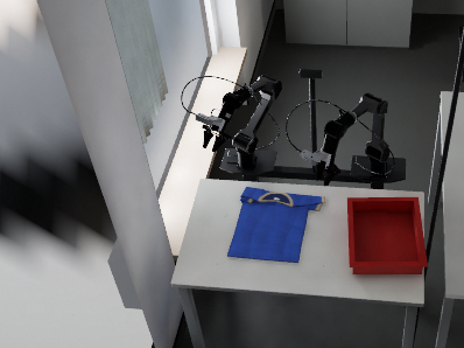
<question>Is the tub located at (x=372, y=245) more than 20 centimeters in width?
1: No
2: Yes</question>
<answer>2</answer>
<question>How far into the scene is the tub located at (x=372, y=245), counting from the camera?
1: 1345 centimeters
2: 473 centimeters
3: 798 centimeters
4: 281 centimeters</question>
<answer>4</answer>
